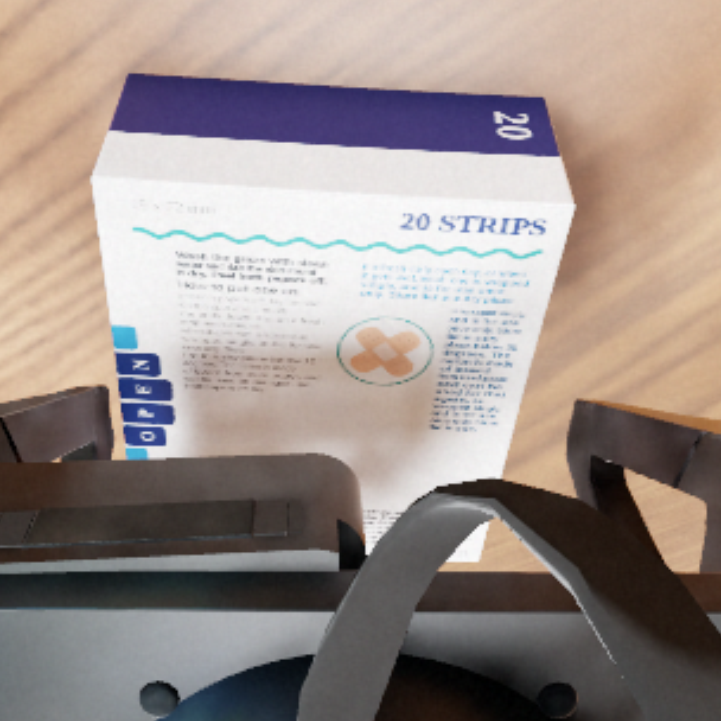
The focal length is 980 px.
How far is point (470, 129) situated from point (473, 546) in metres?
0.102

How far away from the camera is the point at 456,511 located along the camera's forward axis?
0.208 feet

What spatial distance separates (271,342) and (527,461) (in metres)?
0.107

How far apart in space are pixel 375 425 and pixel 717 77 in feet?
0.310

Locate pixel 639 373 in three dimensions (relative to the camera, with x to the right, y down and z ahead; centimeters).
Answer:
(6.8, 0.3, 24.3)

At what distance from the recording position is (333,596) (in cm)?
9.9

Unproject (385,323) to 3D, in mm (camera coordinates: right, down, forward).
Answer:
(4, -7, 180)

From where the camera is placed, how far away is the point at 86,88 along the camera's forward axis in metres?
0.185

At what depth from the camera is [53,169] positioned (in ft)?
0.650

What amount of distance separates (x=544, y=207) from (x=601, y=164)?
44mm

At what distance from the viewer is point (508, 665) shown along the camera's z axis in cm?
10.0

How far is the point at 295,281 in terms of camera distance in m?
0.172

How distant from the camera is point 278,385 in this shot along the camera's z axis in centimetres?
19.2

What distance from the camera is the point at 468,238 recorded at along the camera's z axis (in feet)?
0.542

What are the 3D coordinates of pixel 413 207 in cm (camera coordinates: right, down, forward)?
(0.9, -2.5, 16.0)

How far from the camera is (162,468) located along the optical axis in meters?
0.117

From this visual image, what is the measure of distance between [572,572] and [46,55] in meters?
0.165
